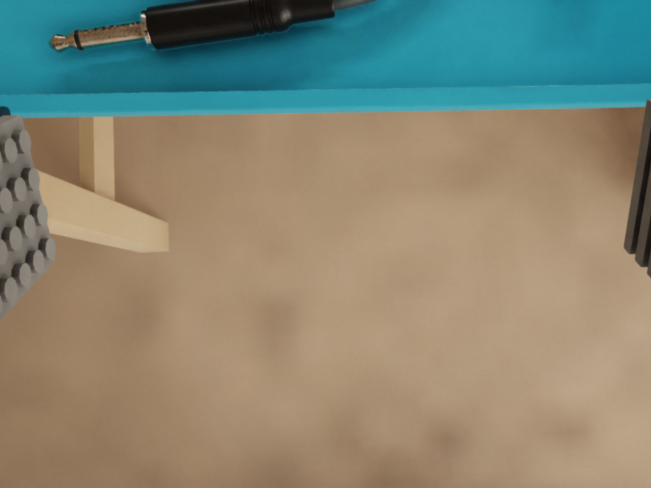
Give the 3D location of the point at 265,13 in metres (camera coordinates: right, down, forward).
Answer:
(-0.018, -0.070, 0.201)

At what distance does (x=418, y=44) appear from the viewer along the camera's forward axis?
0.696 ft

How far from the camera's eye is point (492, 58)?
0.211m

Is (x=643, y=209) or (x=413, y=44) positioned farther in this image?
(x=413, y=44)

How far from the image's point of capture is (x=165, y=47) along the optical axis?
0.683 ft

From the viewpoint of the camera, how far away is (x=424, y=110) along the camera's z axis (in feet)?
0.688

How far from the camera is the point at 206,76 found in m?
0.215

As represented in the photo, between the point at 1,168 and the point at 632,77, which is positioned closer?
the point at 1,168

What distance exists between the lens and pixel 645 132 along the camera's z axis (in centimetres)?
8.6

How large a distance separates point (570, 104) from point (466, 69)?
0.035 metres

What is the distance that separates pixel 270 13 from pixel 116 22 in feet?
0.175

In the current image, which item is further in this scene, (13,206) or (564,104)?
(564,104)

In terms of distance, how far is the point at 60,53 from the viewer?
21.8 cm

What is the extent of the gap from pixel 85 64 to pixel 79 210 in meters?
0.598

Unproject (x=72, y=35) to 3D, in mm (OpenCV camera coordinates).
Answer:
(-78, -64, 207)

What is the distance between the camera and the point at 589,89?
0.666 ft

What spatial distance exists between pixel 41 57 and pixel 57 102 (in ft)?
0.062
